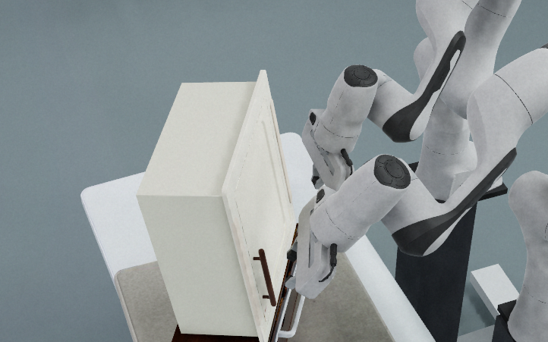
Which one's further back, the cream cupboard at pixel (231, 240) or pixel (487, 245)? Format: JSON Answer: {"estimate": "pixel (487, 245)"}
Need depth of pixel (186, 166) from the camera. Give it in meters. Format: JSON Answer: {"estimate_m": 1.84}
What depth would a depth sensor at the camera report for pixel (458, 217)? Give it in meters. Format: JSON Answer: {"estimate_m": 1.82}
Where along the depth axis is pixel (486, 249), counting from the camera? Give it in meters. Format: JSON Answer: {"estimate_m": 3.71}
Does pixel (268, 325) appear deeper in the image than pixel (48, 251)? Format: JSON Answer: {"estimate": false}
